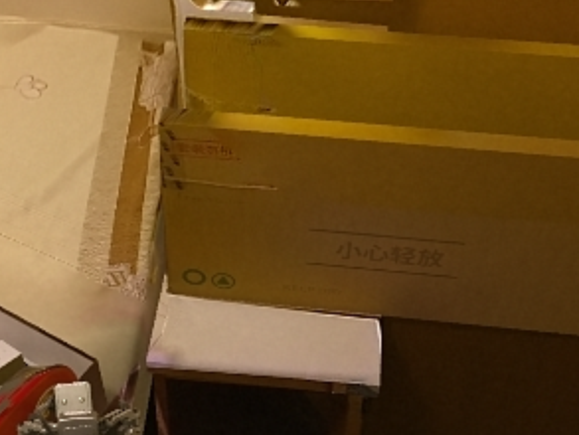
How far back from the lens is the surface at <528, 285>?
1.73 metres.
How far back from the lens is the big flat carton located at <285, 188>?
1.62 metres.
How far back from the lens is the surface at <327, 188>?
1.62 metres.
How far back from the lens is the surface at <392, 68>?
1.73 metres.
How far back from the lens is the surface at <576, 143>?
1.55 metres.
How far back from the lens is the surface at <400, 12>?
1.75 metres.
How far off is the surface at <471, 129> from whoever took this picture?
1.81 metres.
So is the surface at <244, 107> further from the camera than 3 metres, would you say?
No.
